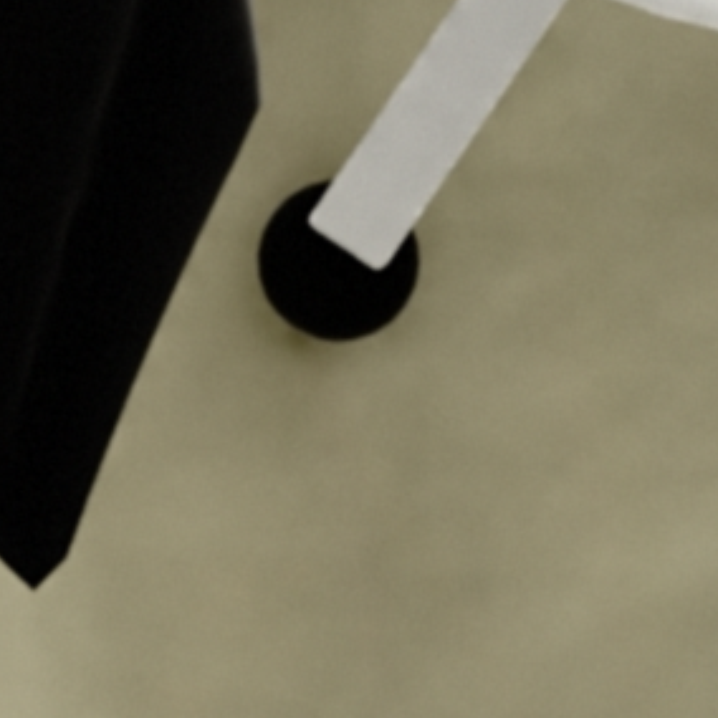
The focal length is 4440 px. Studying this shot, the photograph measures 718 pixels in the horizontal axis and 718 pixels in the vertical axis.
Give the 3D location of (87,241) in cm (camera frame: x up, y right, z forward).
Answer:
(2.7, -6.3, 102.8)

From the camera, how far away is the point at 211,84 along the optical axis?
3.245ft

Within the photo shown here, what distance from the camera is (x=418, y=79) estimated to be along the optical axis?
4.652ft

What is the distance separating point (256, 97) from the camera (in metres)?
1.023

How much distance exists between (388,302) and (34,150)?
0.520m

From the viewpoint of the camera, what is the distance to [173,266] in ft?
3.495

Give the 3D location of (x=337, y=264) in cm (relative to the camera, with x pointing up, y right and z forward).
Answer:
(3.1, -0.7, 146.2)

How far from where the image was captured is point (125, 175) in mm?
1004

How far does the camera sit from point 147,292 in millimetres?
1065

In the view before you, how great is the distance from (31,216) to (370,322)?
1.613 ft

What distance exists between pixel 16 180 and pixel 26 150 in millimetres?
13

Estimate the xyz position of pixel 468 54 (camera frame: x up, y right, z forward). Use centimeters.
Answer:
(9.7, 3.5, 141.7)

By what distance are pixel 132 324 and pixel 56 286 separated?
4.0 centimetres

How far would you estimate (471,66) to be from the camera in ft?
4.649

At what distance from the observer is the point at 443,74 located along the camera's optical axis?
4.651 feet

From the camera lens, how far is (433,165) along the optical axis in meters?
1.419
